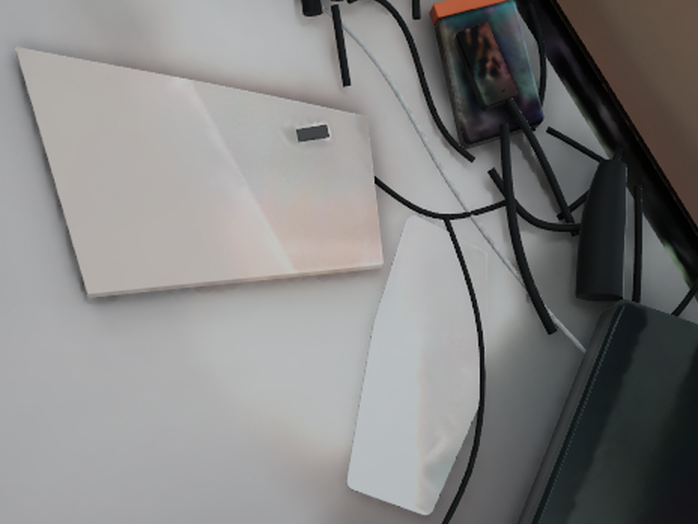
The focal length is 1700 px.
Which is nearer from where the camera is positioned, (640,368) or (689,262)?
(640,368)

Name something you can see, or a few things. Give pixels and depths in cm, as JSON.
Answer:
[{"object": "hub", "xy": [468, 63], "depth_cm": 98.7}, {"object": "power supply", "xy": [659, 443], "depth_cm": 94.4}, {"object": "flat carton", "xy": [157, 176], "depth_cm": 97.1}]

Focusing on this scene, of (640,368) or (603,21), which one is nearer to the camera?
(640,368)

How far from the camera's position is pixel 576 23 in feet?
3.319

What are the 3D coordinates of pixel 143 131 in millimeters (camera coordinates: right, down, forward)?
(-118, -75, 975)

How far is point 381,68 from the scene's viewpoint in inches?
39.72

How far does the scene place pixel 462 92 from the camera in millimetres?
996

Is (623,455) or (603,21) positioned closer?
(623,455)

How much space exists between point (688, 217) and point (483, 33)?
16.2 cm

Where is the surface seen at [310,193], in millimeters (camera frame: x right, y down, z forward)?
(-22, -39, 980)

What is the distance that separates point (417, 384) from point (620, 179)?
0.549ft

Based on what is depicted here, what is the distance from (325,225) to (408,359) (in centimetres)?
9.0

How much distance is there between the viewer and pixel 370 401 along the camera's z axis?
3.193ft

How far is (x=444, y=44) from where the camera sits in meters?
1.001

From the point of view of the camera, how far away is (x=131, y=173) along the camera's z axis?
38.18 inches

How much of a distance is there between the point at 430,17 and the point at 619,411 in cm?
26.1

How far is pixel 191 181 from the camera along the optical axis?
973mm

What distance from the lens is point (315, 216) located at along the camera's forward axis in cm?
97.7
